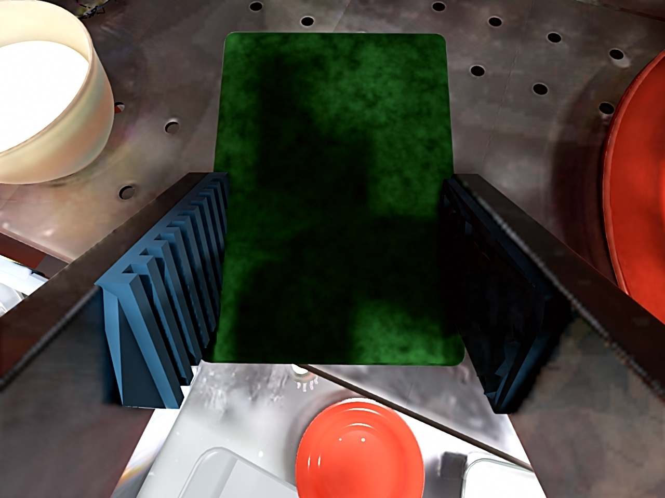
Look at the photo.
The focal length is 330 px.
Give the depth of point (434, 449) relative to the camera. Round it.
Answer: ~0.51 m
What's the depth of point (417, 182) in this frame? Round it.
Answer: ~0.07 m
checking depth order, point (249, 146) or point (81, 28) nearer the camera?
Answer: point (249, 146)
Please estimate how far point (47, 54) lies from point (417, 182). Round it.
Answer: ~0.21 m
